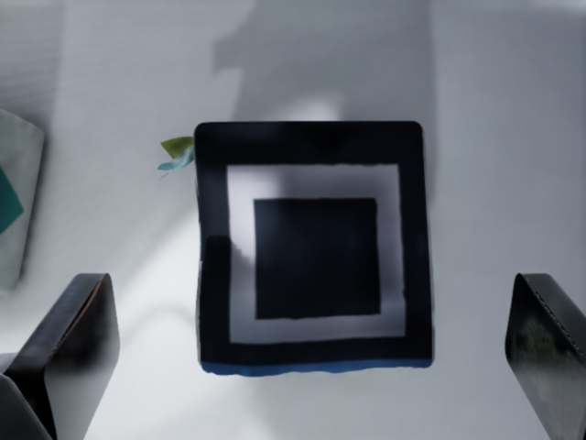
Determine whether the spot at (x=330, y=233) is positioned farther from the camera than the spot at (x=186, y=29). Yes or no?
No.
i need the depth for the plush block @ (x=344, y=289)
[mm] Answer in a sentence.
The estimated depth of the plush block @ (x=344, y=289) from the camera is 189 mm.
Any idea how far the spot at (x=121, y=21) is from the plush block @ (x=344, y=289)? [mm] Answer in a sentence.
The straight-line distance between the spot at (x=121, y=21) and the plush block @ (x=344, y=289) is 168 mm.
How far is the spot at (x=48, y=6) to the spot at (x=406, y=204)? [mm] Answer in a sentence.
The real-world distance between the spot at (x=48, y=6) and the spot at (x=406, y=204) is approximately 193 mm.
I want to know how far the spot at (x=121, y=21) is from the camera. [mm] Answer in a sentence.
From the look of it, the spot at (x=121, y=21) is 274 mm from the camera.
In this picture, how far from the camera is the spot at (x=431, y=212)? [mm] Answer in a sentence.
The spot at (x=431, y=212) lies at roughly 269 mm from the camera.
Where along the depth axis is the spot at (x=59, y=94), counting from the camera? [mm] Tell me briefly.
The depth of the spot at (x=59, y=94) is 274 mm.
